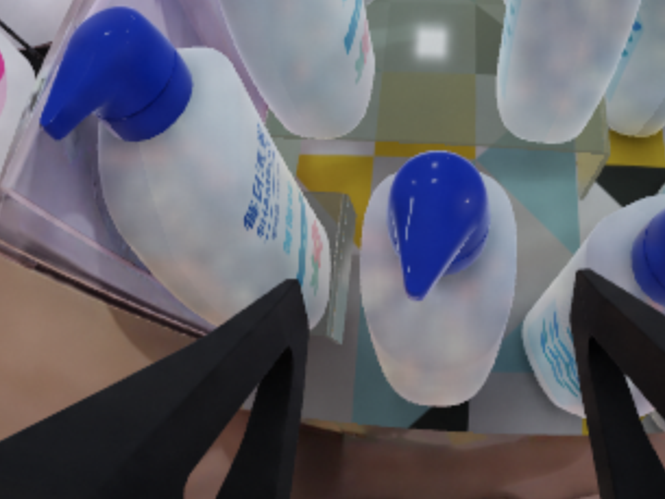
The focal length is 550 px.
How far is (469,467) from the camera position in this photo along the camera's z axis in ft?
1.580

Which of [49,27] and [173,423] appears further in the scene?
[49,27]

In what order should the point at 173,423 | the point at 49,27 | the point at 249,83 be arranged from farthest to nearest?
1. the point at 249,83
2. the point at 49,27
3. the point at 173,423

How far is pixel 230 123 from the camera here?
0.193m

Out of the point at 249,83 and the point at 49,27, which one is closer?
the point at 49,27

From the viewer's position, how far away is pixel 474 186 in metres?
0.162

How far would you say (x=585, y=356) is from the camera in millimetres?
98

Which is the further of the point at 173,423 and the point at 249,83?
the point at 249,83

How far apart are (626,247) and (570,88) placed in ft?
0.342

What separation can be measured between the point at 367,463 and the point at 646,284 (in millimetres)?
389

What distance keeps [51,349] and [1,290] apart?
4.0cm

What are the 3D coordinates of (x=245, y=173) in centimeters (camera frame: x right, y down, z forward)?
(-3.3, -2.8, 20.4)

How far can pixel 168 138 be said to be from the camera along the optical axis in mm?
182

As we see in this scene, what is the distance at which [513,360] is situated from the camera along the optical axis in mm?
371

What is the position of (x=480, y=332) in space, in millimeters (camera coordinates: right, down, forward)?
(57, 33, 207)

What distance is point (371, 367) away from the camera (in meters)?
0.389

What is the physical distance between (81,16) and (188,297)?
0.129 meters

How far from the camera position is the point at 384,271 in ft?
0.671

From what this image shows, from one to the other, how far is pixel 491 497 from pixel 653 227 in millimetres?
391

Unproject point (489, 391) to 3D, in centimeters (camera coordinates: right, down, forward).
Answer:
(10.7, 10.1, 36.8)

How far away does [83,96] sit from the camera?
14.7 centimetres

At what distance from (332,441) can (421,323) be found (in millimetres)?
346

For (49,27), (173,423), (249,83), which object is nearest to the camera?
(173,423)
